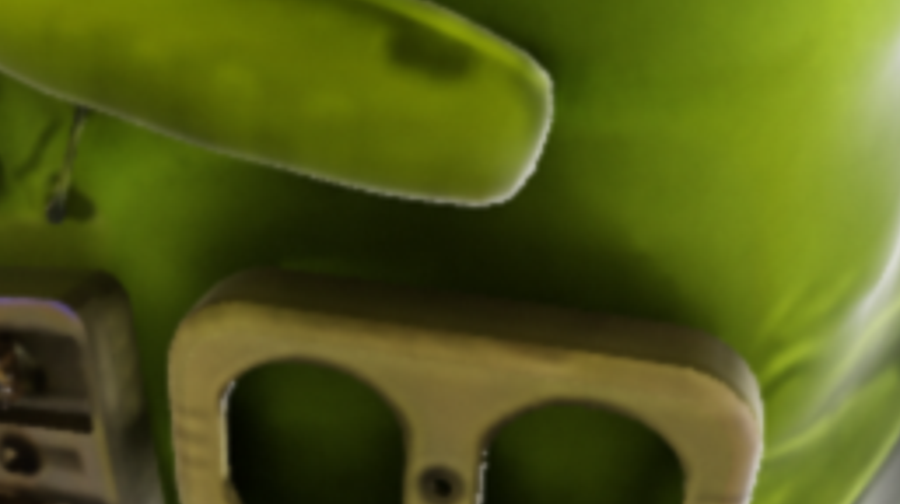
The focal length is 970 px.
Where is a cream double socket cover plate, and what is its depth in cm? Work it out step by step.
Position in the image: (450, 411)
Edge pixels: (171, 408), (748, 494)
Size in pixels = sqrt((748 - 171)^2 + (494 - 408)^2) = 583 px
Physical size ≈ 8.3 cm
Depth = focal length * physical size / size in pixels = 970 * 8.3 / 583 = 13.8 cm
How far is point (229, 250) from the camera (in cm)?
14.5
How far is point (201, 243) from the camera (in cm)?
14.5
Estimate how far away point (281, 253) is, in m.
0.143
